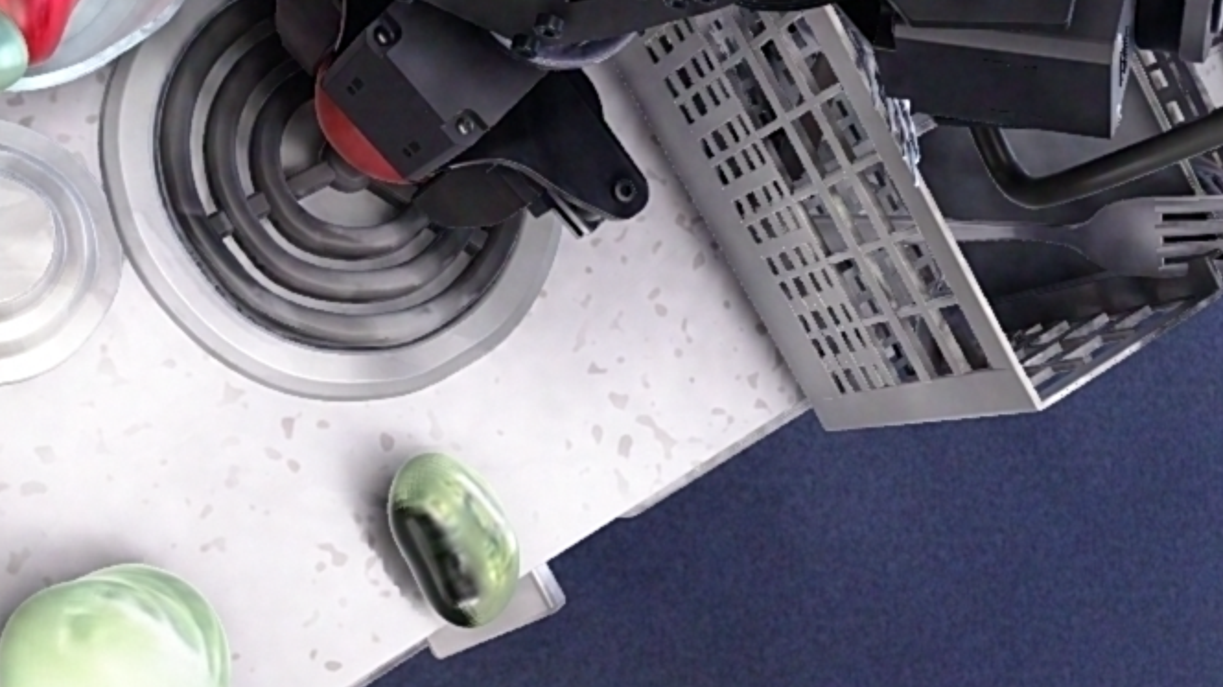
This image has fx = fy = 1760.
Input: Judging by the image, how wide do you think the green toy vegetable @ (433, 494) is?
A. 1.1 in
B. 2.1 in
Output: A
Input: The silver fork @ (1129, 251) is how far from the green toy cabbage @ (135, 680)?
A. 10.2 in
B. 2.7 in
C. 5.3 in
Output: A
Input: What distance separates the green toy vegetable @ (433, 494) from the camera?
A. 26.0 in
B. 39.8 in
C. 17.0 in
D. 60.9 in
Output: C
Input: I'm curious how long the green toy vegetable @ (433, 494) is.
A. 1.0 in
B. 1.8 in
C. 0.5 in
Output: B
